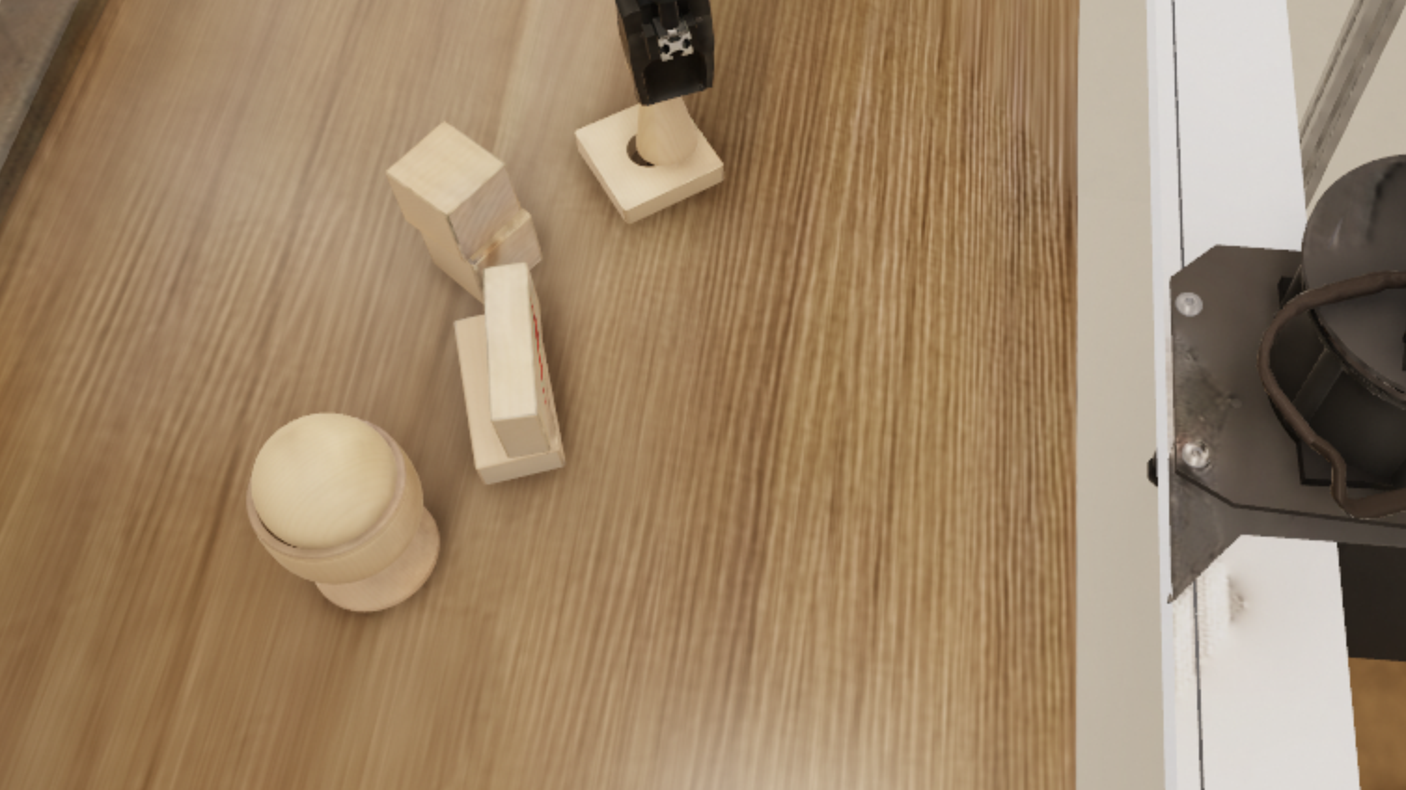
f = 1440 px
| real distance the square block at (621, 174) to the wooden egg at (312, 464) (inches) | 7.2 |
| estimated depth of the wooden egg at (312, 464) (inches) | 16.6 |
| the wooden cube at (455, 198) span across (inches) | 1.6 |
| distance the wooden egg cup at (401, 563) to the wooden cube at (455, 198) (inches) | 4.9 |
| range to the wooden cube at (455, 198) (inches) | 19.6 |
